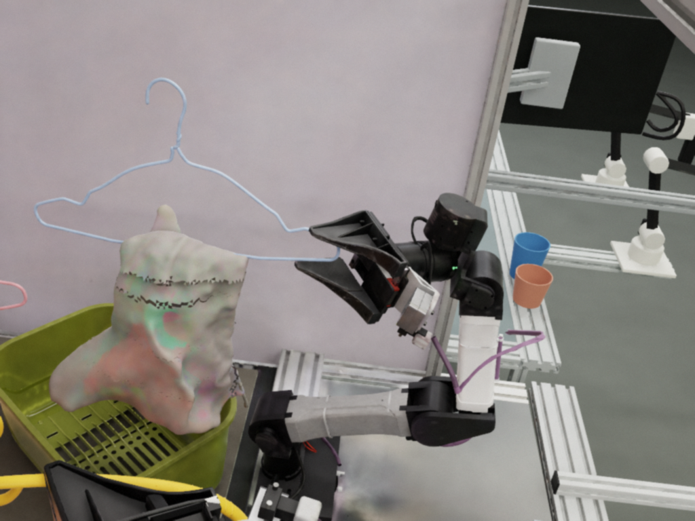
the surface at (60,65) depth: 1.25 m
the blue hanger at (105,184) depth value: 0.93 m
lens-to-yellow hanger at (36,479) distance: 0.53 m
range the surface at (60,65) to the grey garment at (194,374): 0.60 m
